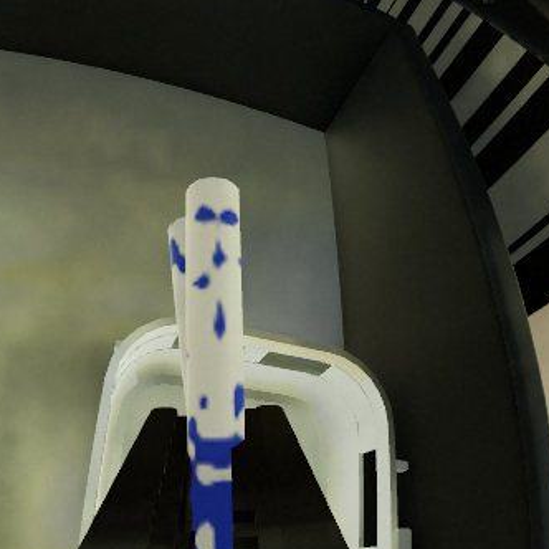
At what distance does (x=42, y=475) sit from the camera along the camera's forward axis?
144 mm

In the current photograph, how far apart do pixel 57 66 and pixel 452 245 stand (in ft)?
0.842

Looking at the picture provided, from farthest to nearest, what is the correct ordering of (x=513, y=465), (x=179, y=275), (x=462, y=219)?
(x=462, y=219) → (x=513, y=465) → (x=179, y=275)

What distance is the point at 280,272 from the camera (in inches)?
9.42

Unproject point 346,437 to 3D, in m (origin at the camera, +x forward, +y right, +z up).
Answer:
(0.185, 0.031, -0.067)

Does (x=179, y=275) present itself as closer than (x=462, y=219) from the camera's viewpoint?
Yes

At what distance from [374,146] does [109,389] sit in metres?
0.188

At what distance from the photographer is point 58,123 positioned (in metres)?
0.235

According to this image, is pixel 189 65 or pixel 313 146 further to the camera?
pixel 313 146

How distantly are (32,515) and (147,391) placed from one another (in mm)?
67

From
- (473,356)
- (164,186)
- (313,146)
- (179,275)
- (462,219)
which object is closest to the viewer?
(179,275)

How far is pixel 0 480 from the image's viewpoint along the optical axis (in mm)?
136

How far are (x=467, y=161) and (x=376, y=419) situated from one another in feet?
0.365

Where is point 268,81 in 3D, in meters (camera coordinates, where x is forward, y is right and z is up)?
(0.287, -0.002, 0.126)

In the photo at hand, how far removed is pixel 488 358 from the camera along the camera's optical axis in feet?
0.454

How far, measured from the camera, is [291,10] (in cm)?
24.5

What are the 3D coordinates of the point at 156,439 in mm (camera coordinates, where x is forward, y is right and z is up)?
(52, -14, -20)

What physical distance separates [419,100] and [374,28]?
0.076 meters

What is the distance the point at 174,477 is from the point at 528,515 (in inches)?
4.34

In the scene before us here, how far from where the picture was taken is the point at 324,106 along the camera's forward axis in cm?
30.4

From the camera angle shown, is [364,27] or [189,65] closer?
[364,27]

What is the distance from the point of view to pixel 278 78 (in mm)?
285

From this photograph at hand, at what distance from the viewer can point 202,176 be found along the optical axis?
0.254m
